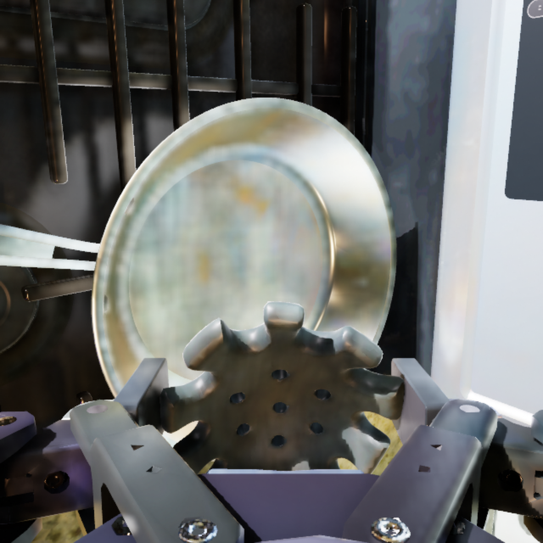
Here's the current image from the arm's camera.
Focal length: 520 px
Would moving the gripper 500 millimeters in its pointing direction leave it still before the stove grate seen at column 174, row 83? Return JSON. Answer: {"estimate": false}
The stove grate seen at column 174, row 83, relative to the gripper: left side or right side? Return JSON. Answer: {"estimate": "left"}
